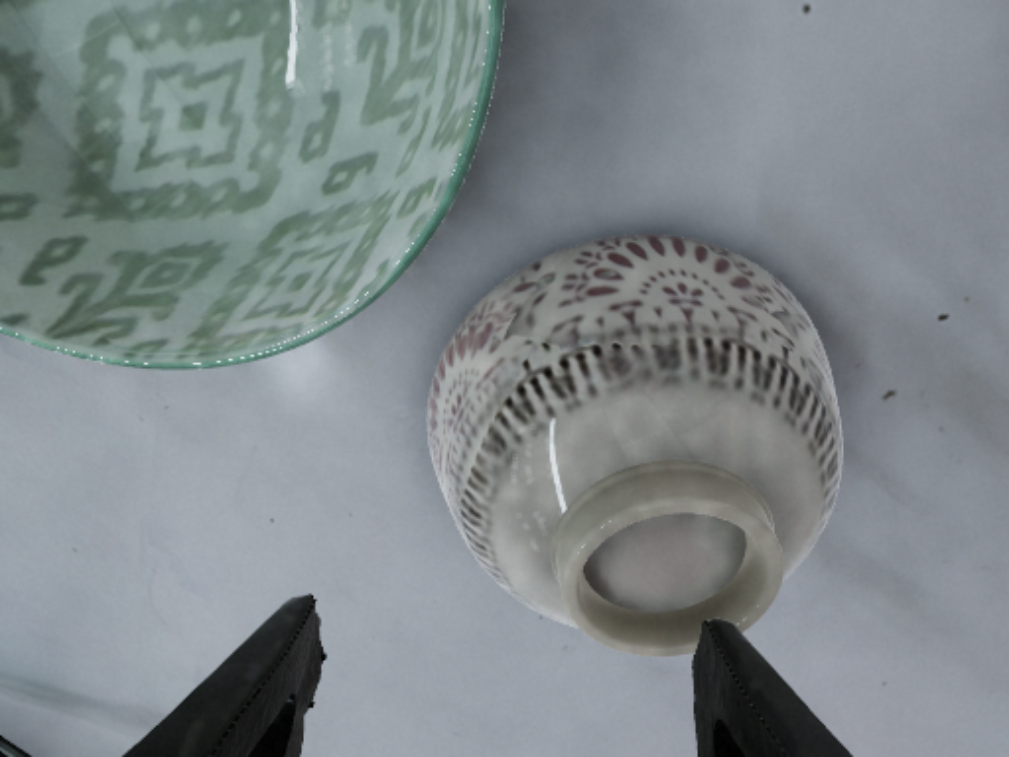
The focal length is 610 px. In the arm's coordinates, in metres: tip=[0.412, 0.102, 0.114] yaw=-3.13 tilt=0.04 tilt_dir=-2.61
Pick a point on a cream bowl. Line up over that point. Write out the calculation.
Cream bowl: at (607, 507)
Going straight down, the gripper lands at: (509, 478)
Offset right in the picture ≈ 0.020 m
Offset up in the picture ≈ 0.004 m
Picture right, in the arm's axes = (cos(yaw), sin(yaw)) = (cos(-3.13), sin(-3.13)) = (-1.000, -0.012)
Picture up, in the arm's axes = (-sin(yaw), cos(yaw)) = (0.012, -1.000)
Move = offset right * picture right + offset up * picture up = 0.020 * (-1.000, -0.012) + 0.004 * (0.012, -1.000) = (-0.020, -0.004) m
Target = tip + move = (0.412, 0.102) + (-0.020, -0.004) = (0.392, 0.098) m
Length of the move = sqrt((-0.020)^2 + (-0.004)^2) = 0.02040 m
Lined up already (within 0.02 m)? 0.02040 >= 0.02, so no
